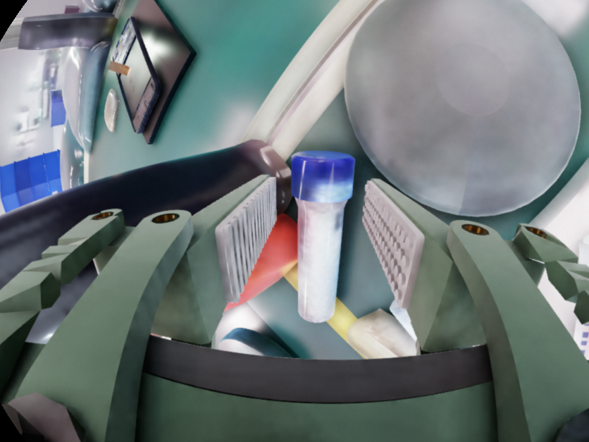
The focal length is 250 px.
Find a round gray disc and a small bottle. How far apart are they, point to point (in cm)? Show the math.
Round gray disc: at (483, 139), depth ≈ 8.6 cm
Small bottle: at (320, 237), depth ≈ 13.7 cm
Difference across the image ≈ 8.0 cm
Depth difference = 13.7 − 8.6 = 5.1 cm
Straight-line distance = √(difference across the image² + depth difference²) = √(8.0² + 5.1²) = 9.5 cm
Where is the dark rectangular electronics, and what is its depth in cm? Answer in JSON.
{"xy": [142, 96], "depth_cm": 20.3}
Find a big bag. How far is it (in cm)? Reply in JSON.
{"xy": [84, 65], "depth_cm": 22.9}
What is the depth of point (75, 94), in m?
0.26
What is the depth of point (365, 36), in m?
0.10
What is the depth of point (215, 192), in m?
0.13
